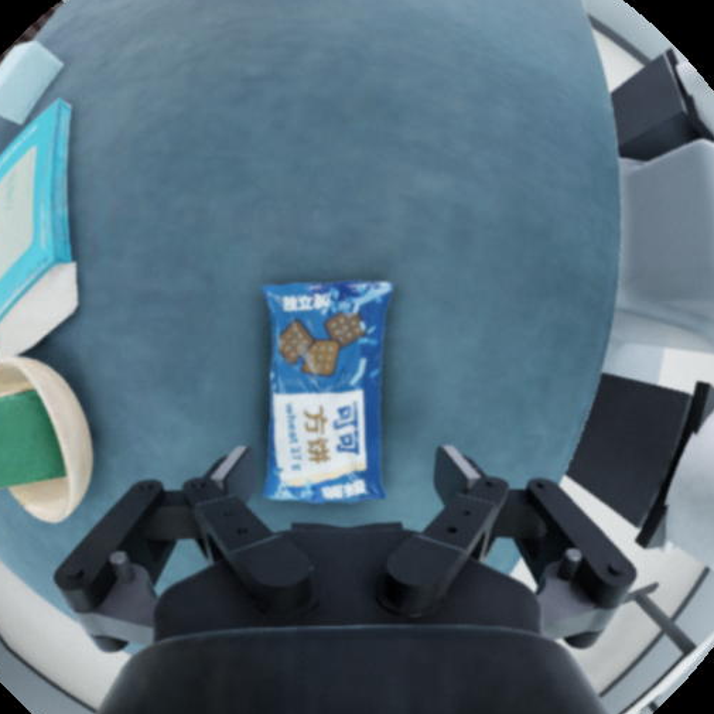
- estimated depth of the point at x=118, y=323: 6.1 in
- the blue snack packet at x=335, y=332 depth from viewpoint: 5.8 in
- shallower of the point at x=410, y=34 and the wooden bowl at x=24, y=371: the wooden bowl at x=24, y=371
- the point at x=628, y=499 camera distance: 8.8 in
